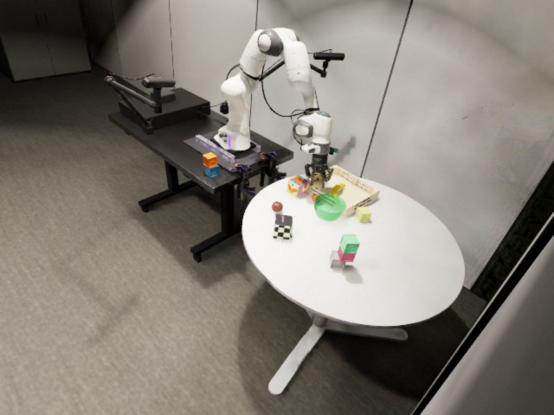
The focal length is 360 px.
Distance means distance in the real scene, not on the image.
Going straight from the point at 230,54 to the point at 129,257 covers 1.94 meters.
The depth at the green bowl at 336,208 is 1.75 meters.
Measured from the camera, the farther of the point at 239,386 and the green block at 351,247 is the point at 239,386.
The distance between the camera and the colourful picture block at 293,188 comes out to 1.81 meters.
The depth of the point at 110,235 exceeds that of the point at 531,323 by 2.16 meters.
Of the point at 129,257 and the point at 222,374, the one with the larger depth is the point at 129,257.
